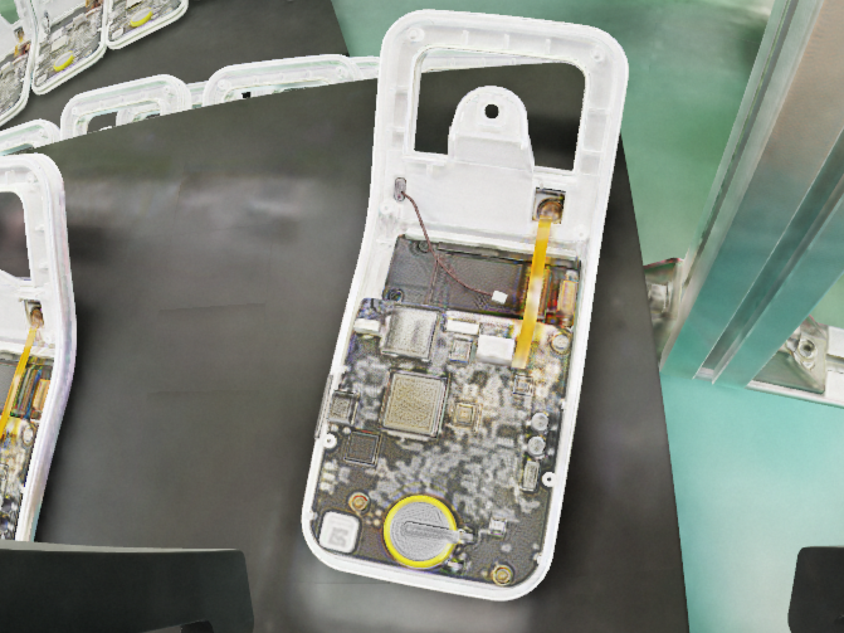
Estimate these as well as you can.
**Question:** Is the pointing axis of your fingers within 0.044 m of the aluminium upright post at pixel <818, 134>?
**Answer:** no

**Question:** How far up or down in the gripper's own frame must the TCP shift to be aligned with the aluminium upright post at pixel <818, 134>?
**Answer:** up by 0.083 m

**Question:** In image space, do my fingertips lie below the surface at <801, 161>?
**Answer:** yes

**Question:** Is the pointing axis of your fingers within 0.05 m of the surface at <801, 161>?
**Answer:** no

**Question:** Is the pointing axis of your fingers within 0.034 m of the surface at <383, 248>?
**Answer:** no

